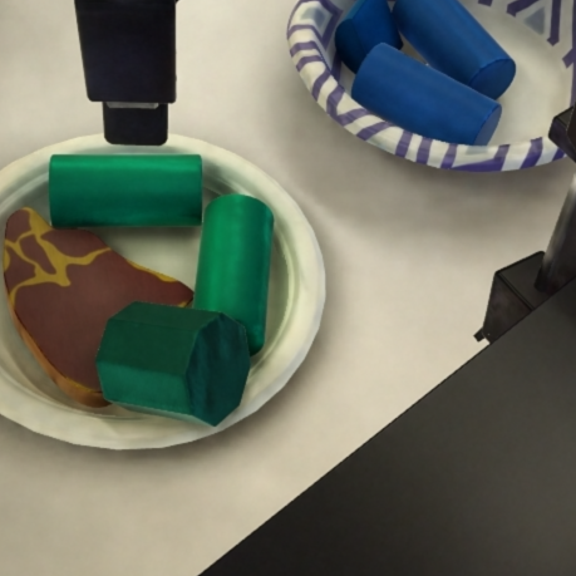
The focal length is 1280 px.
Along the camera's viewing axis, the green cylinder @ (122, 192) is 50.4 centimetres out.
Along the camera's viewing axis, the blue cylinder @ (428, 23) is 57.7 centimetres out.
Along the camera's viewing axis, point (33, 232) is 50.7 centimetres out.
Along the camera's viewing axis, the green eight sided block @ (195, 352) is 43.5 centimetres out.
Along the camera's viewing axis, point (158, 101) is 39.1 centimetres out.
